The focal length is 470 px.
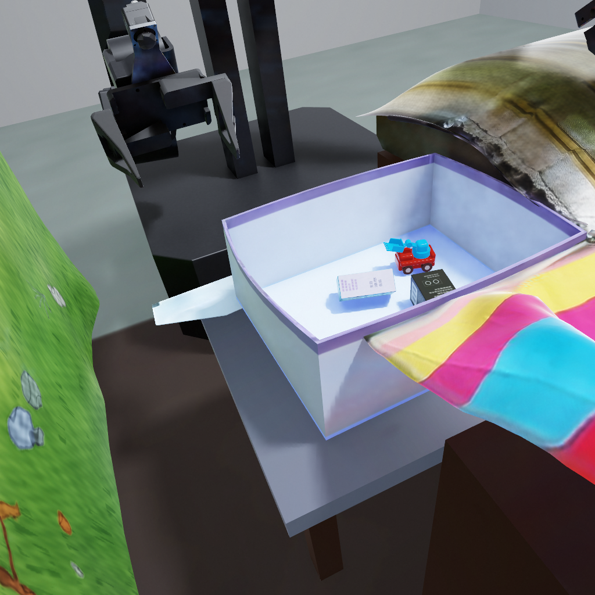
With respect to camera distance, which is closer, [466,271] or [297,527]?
[297,527]

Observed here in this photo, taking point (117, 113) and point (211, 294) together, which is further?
point (211, 294)

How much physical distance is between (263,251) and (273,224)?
0.124 ft

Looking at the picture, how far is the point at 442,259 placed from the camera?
63.4 centimetres

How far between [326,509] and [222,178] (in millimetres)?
837

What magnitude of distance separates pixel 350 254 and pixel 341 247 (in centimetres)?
2.2

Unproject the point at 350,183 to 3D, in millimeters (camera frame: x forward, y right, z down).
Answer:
(599, 67, -146)

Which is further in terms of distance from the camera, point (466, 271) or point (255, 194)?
point (255, 194)

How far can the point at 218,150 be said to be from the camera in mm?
1210

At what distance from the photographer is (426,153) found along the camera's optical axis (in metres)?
0.677

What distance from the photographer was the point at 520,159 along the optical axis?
1.723ft

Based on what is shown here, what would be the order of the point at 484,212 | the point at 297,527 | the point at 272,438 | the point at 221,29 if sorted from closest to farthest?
the point at 297,527 < the point at 272,438 < the point at 484,212 < the point at 221,29

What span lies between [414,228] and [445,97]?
0.589 ft

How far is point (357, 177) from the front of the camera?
599 mm

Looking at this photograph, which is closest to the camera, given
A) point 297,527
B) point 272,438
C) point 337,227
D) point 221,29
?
point 297,527

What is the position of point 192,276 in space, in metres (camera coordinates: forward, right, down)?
(0.863, -0.194, -0.038)

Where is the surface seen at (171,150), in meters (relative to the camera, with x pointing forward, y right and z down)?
(0.843, -0.227, -0.265)

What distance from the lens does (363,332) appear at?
1.264 feet

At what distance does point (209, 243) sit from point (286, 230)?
1.026ft

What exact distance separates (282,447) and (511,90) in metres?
0.479

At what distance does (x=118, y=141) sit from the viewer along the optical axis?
1.500 ft

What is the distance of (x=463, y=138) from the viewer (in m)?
0.581

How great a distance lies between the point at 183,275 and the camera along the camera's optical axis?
2.853ft
